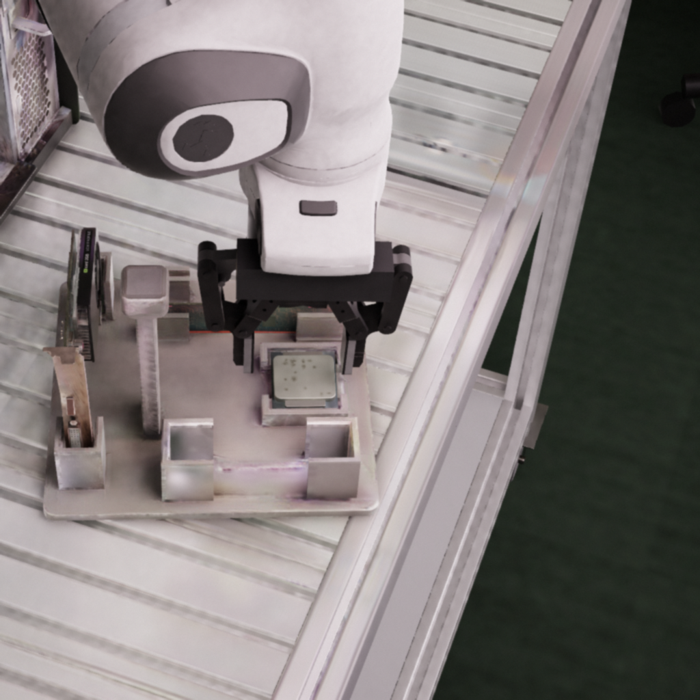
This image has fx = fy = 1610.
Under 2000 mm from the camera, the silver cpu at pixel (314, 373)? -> yes
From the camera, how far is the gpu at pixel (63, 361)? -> about 966 mm
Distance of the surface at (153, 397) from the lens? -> about 1057 mm
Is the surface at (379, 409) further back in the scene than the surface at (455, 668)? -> no
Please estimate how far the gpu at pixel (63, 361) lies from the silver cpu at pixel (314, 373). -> about 207 mm
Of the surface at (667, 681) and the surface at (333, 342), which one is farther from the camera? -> the surface at (667, 681)
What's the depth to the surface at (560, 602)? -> about 2013 mm
